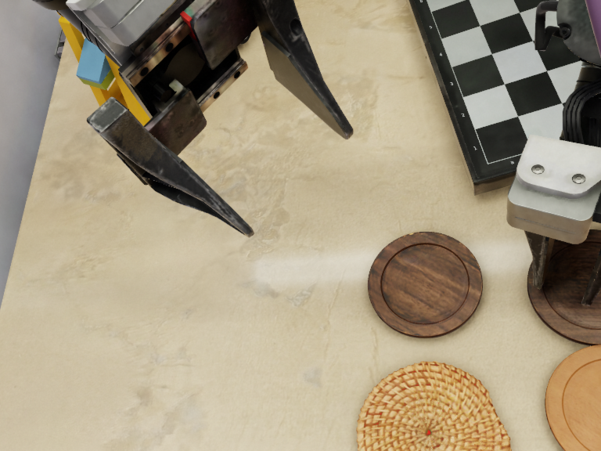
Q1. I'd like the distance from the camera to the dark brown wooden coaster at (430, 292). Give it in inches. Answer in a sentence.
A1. The camera is 20.5 inches from the dark brown wooden coaster at (430, 292).

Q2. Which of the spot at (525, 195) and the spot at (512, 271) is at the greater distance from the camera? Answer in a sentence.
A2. The more distant is the spot at (512, 271).

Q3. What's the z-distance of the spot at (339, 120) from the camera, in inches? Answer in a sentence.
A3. Its depth is about 16.1 inches.

